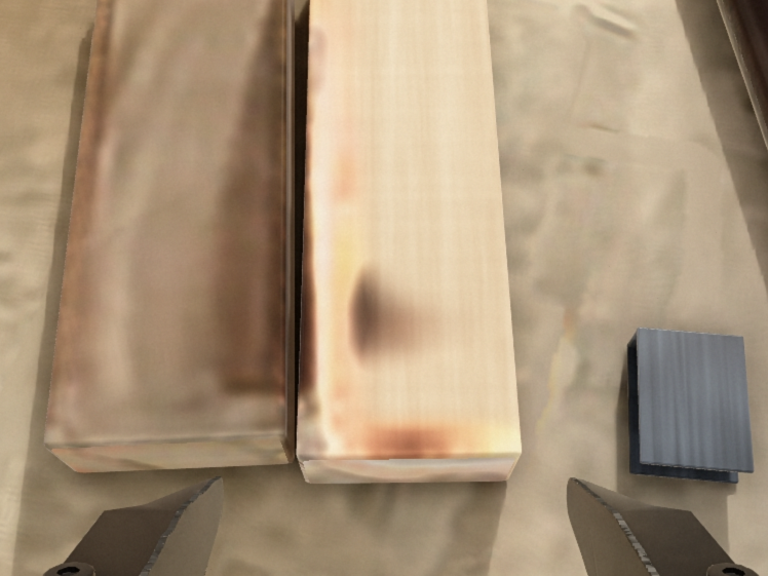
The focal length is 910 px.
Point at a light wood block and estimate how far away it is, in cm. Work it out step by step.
Location: (406, 356)
Edge pixels: (302, 234), (505, 234)
Apparent span = 505 − 302 = 203 px
Physical span ≈ 4.7 cm
Depth = focal length × physical span ÷ apparent span = 910 × 4.7 ÷ 203 = 21.1 cm
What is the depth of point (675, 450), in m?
0.20
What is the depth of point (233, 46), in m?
0.24
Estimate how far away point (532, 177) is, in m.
0.25
